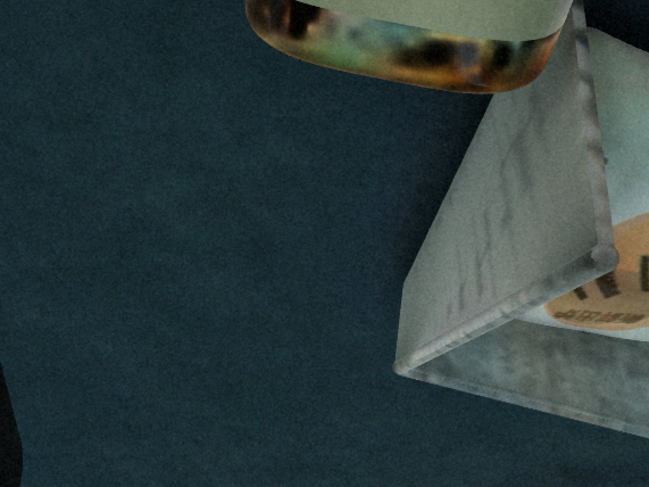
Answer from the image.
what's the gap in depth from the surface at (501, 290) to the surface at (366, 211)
approx. 3.9 inches
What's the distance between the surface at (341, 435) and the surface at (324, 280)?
approx. 4.0 inches
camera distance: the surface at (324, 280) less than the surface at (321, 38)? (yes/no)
no
